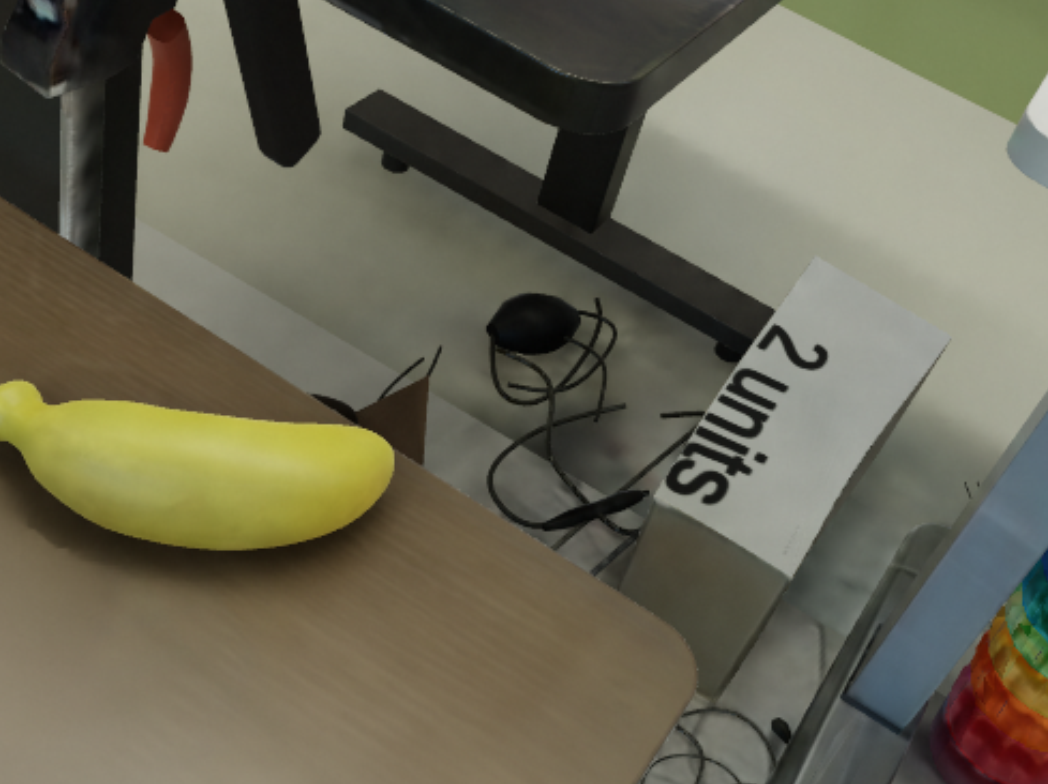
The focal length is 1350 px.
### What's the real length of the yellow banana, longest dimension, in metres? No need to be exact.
0.08 m

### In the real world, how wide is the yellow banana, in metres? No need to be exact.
0.03 m

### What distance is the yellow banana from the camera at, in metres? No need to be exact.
0.31 m

